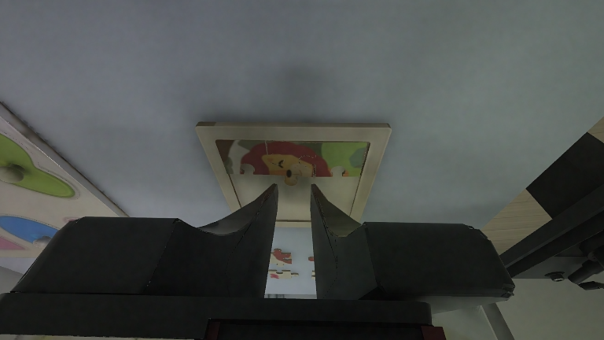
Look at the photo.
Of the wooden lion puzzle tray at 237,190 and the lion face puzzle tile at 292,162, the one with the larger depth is the wooden lion puzzle tray.
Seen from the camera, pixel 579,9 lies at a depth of 8.3cm.
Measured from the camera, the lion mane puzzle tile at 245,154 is 13.4cm away.
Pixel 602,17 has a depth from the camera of 8.4cm.
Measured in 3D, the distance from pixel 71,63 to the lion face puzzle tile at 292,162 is 11.8cm.
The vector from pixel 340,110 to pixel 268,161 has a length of 5.4cm.
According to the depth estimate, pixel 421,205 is 17.7cm from the camera.
